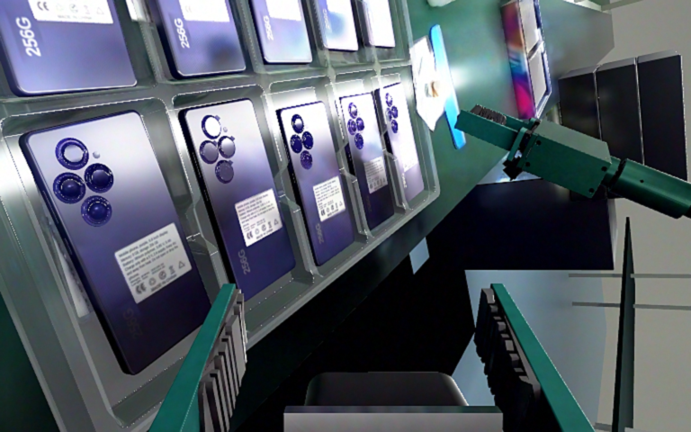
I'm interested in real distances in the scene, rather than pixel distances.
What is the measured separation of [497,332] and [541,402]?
0.085 feet

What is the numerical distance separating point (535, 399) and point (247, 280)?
1.017 feet

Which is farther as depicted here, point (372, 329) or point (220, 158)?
point (372, 329)

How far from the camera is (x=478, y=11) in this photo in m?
1.060

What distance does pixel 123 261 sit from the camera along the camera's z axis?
0.999 feet

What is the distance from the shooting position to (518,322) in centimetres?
13.9

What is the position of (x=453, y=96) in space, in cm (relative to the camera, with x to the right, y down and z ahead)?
(20.2, -22.3, 87.4)

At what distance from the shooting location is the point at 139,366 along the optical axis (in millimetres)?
309

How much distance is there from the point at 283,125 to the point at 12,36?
0.752 ft

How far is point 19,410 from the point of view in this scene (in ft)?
0.859

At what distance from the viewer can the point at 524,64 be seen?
49.43 inches

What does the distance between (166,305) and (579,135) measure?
21.40 inches

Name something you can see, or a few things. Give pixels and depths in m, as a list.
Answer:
- multicoloured box [510, 11]: 1.212 m
- blue strip [435, 46]: 0.817 m
- purple phone [253, 203]: 0.408 m

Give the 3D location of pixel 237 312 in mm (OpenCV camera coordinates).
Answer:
(-34, 30, 147)

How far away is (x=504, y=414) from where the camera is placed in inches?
5.21

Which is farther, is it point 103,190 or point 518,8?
point 518,8

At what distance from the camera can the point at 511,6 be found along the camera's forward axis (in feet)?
3.957

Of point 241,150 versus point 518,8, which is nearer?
point 241,150
